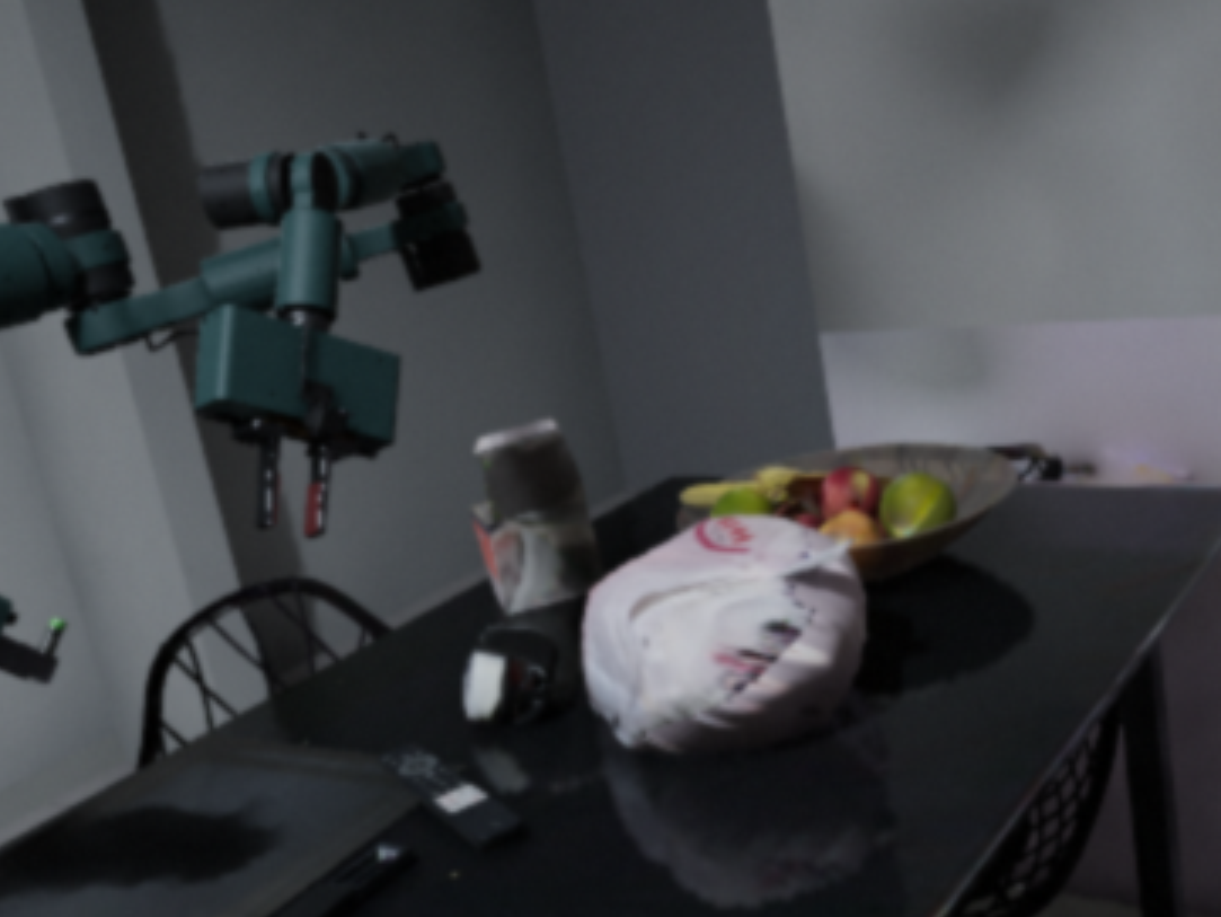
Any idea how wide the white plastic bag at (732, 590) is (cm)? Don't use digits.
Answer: twenty-four centimetres
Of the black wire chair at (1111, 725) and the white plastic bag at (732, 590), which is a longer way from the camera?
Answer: the black wire chair
